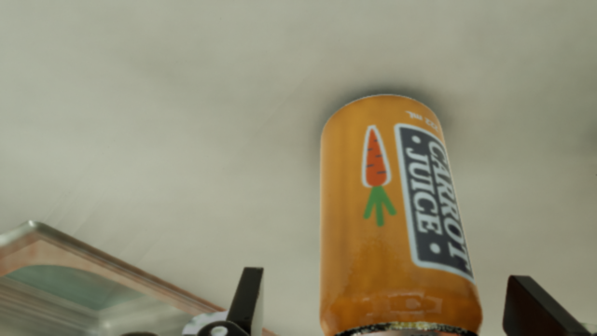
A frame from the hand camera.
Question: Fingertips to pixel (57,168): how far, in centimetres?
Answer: 18.7

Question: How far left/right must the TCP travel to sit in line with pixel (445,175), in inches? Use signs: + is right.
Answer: 1.1

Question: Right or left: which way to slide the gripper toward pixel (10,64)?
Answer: left

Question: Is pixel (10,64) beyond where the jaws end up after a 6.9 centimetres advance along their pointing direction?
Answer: Nope

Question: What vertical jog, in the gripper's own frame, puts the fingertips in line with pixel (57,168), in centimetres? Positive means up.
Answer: 2.4

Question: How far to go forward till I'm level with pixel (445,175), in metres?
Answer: 0.011

